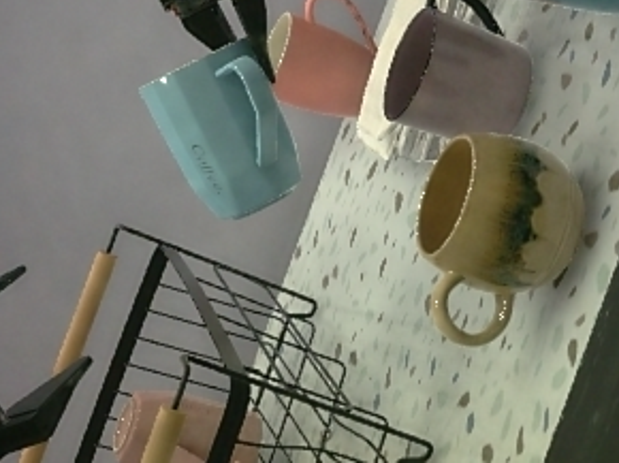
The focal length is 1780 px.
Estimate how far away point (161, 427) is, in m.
1.153
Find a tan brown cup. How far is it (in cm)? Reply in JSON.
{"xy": [524, 201], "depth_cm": 111.0}
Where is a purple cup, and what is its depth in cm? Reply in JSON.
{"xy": [496, 77], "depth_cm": 129.7}
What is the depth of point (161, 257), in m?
1.582
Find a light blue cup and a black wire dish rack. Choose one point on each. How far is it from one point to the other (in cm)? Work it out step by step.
Light blue cup: pixel (242, 116), depth ≈ 120.6 cm
Black wire dish rack: pixel (225, 446), depth ≈ 118.5 cm
Offset across the image ≈ 22.0 cm
Depth offset = 120.6 - 118.5 = 2.1 cm
Total distance = √(offset across the image² + depth offset²) = √(22.0² + 2.1²) = 22.1 cm
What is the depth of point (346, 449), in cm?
142.0
